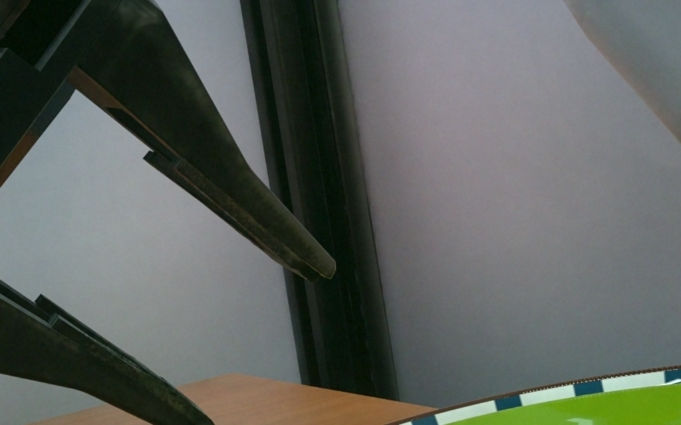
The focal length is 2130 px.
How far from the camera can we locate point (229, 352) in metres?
0.862

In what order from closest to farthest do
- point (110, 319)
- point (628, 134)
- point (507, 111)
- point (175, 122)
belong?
point (175, 122), point (628, 134), point (507, 111), point (110, 319)

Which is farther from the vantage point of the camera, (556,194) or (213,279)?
(213,279)

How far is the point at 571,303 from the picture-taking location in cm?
74.3

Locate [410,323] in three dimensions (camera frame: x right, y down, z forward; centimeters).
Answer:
(2.8, 4.4, 84.7)

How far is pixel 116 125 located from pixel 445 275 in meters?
0.143

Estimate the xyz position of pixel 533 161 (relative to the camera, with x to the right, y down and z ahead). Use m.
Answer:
(0.068, -0.018, 0.748)

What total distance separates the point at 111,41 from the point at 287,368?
18.24 inches

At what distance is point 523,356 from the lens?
778mm

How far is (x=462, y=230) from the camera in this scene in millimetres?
799

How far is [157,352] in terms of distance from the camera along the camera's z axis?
84.8 centimetres

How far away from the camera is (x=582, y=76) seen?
2.337 feet

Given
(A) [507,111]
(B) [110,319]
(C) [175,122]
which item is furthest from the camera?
(B) [110,319]

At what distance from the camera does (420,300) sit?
0.837 meters

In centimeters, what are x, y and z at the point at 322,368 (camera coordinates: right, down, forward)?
(-0.7, 6.2, 85.3)

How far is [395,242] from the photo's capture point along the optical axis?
2.777ft

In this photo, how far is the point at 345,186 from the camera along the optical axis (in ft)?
2.792

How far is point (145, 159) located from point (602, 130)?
0.871 feet

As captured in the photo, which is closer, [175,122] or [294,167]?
[175,122]

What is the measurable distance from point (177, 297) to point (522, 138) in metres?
0.174

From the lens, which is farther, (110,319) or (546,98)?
(110,319)

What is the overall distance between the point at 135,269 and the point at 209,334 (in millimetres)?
42

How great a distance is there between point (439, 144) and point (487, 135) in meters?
0.034
